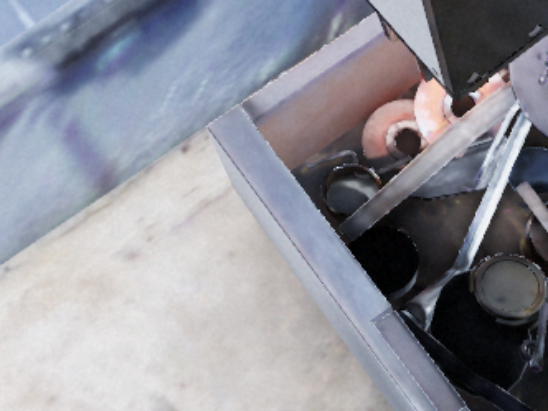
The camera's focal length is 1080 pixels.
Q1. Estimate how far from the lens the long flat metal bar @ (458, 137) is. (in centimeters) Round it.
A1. Roughly 61 cm.

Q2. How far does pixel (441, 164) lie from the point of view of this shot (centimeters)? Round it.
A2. Roughly 61 cm.

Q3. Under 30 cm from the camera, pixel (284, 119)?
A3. No.

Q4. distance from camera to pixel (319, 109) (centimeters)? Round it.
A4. Roughly 59 cm.

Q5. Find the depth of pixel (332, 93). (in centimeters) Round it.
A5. Roughly 58 cm.

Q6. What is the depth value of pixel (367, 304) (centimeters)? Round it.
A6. Roughly 51 cm.

